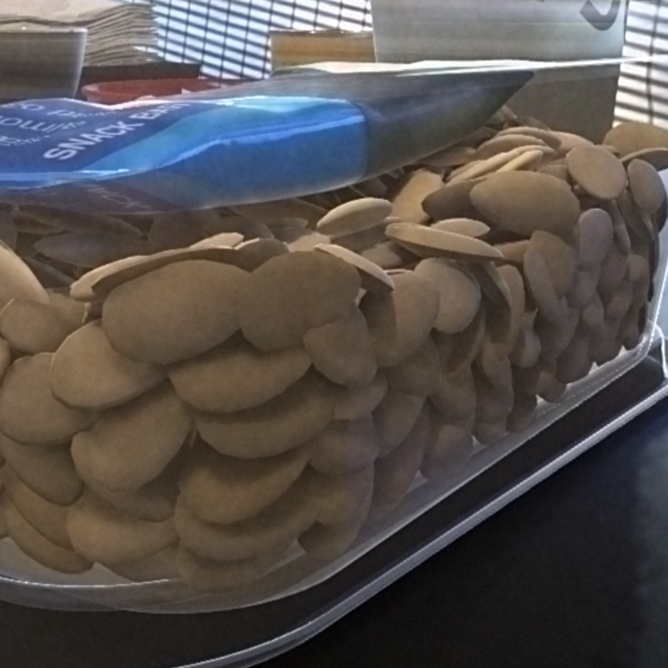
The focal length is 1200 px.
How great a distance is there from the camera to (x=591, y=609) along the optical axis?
152 mm

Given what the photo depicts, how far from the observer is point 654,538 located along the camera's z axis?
0.561 feet

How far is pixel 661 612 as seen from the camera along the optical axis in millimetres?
150

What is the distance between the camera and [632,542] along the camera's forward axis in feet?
0.559

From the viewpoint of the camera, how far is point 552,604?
0.506ft

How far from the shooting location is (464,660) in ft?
0.467
